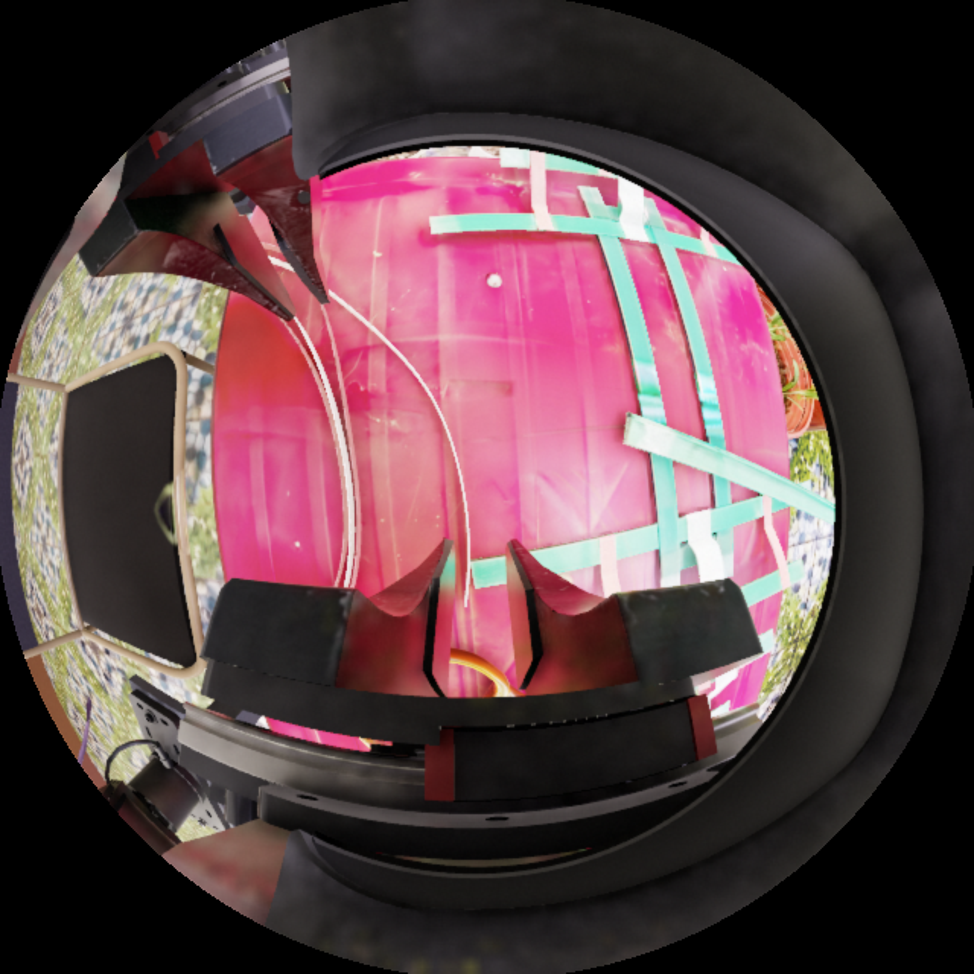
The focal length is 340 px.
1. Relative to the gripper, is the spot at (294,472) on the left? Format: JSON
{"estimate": true}
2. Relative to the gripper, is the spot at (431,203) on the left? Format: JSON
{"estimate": true}
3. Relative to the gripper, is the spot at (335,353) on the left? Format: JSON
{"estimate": true}
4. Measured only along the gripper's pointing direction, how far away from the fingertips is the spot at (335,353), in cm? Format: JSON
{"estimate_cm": 8.7}
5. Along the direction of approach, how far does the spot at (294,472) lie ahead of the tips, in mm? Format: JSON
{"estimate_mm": 44}
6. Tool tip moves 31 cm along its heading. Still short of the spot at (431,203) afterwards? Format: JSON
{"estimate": false}
